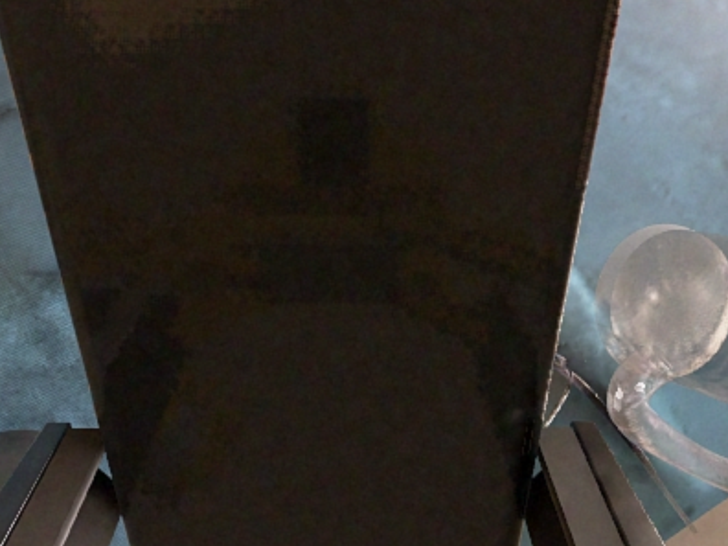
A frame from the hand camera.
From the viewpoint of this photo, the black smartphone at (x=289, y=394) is 0.107 m away.
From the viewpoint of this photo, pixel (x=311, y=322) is 0.100 m away.
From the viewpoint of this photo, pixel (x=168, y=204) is 0.090 m away.
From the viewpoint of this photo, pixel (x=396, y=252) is 0.094 m away.
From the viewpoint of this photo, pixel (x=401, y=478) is 0.117 m away.
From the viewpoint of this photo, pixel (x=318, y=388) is 0.106 m away.
